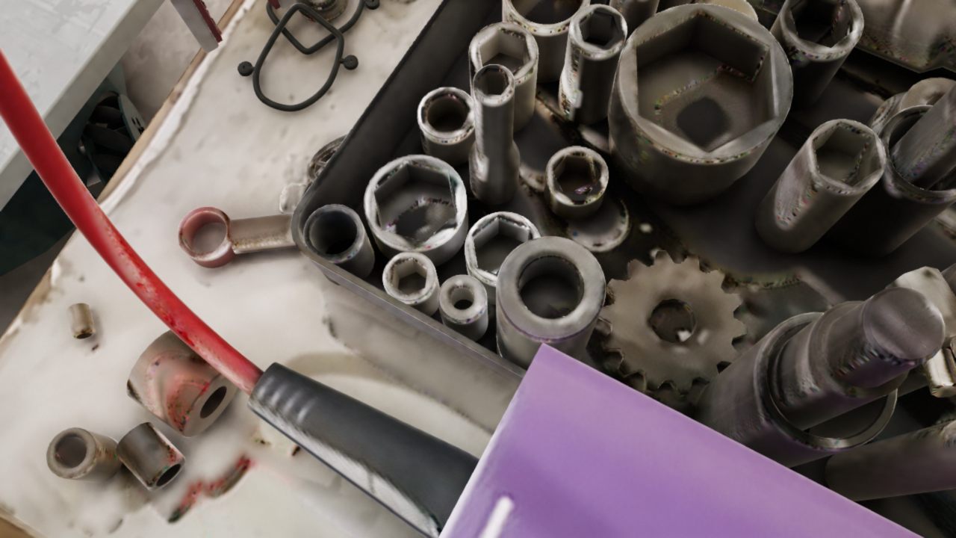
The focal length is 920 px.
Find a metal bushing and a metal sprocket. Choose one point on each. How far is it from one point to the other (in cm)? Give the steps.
Metal bushing: pixel (76, 459), depth ≈ 31.0 cm
Metal sprocket: pixel (715, 306), depth ≈ 32.0 cm
Gap in the image plane ≈ 22.4 cm
Depth gap = 32.0 - 31.0 = 1.0 cm
Distance = √(gap in the image plane² + depth gap²) = √(22.4² + 1.0²) = 22.4 cm
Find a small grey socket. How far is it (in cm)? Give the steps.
Location: (458, 317)
Opposite edges: (439, 308), (487, 308)
Apparent size = 487 - 439 = 48 px
True size ≈ 1.6 cm
Distance from the camera = focal length · true size / apparent size = 920 · 1.6 / 48 = 30.7 cm
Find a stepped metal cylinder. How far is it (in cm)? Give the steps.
Location: (843, 356)
Opposite edges: (834, 305), (875, 399)
Apparent size = √((875 - 834)² + (399 - 305)²) = 103 px
True size ≈ 2.3 cm
Distance from the camera = focal length · true size / apparent size = 920 · 2.3 / 103 = 20.5 cm
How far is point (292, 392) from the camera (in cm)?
28.3
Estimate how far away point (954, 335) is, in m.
0.254
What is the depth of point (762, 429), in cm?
24.7
